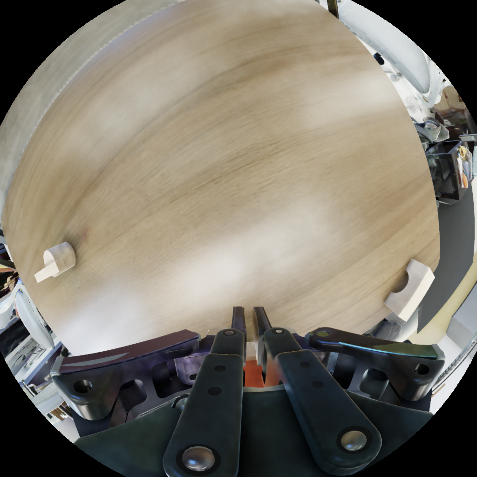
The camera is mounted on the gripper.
How distant is point (235, 244) from the gripper fingertips? Report lengths in centimetres. Answer in JSON.
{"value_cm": 5.6}

Which of the two, point (307, 240) or point (43, 241), is closer to the fingers of the gripper? Answer in JSON.
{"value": "point (307, 240)"}

